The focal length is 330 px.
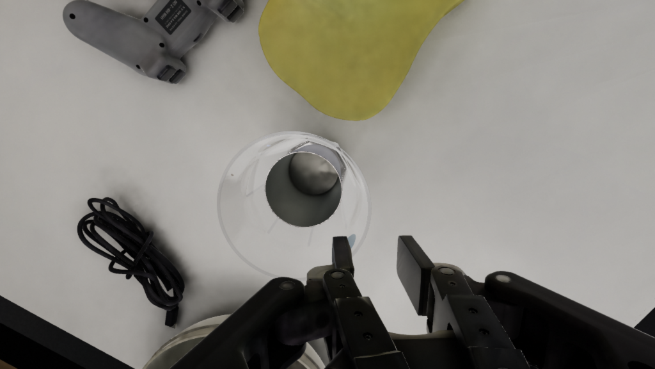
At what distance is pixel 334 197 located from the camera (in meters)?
0.297

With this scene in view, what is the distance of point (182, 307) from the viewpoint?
1.276 feet

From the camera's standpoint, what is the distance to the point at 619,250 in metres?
0.345

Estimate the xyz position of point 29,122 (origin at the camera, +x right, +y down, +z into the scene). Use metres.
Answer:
(-0.315, -0.066, 0.352)

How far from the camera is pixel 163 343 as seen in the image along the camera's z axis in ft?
1.315

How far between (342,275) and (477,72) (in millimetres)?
274

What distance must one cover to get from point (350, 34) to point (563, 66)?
0.211 meters

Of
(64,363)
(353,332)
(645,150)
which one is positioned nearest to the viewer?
(353,332)

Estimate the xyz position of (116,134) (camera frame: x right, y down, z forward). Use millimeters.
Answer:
(-222, -53, 349)

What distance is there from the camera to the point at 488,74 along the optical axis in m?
0.316

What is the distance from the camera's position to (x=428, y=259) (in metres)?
0.142

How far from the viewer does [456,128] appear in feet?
1.076

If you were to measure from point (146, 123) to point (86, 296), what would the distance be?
22.4 centimetres

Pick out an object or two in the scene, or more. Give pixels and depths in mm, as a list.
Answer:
- grey game controller (135, 37): 292 mm
- grey cup (316, 184): 338 mm

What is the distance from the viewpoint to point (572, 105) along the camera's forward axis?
12.49 inches

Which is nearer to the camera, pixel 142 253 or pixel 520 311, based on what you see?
pixel 520 311

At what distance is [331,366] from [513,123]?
1.042ft

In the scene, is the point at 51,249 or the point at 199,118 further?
the point at 51,249
